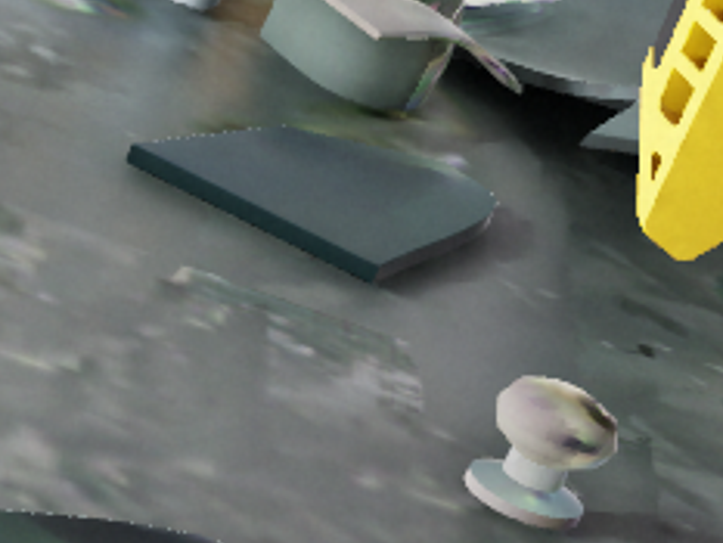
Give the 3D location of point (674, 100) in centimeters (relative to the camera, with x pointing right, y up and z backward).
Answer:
(6.4, 3.5, -101.4)

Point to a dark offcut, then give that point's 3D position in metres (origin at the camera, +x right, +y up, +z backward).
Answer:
[327,206], at (-0.008, 0.015, -1.120)

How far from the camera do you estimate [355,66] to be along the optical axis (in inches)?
46.89

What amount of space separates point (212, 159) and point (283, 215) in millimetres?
25

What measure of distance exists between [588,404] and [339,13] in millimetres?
190

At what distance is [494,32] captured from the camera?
125.8 centimetres

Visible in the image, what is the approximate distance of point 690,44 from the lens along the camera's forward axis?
3.312 feet

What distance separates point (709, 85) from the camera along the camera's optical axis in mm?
997

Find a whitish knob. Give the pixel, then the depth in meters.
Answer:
(535, 473), 1.024 meters

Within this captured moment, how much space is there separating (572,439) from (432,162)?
0.164 m

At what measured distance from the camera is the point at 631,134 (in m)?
1.108

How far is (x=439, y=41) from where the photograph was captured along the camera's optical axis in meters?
1.188

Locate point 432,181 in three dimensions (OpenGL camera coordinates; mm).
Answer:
(17, 21, -1156)

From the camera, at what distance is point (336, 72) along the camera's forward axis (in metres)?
1.194

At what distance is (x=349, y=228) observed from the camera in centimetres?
111.3
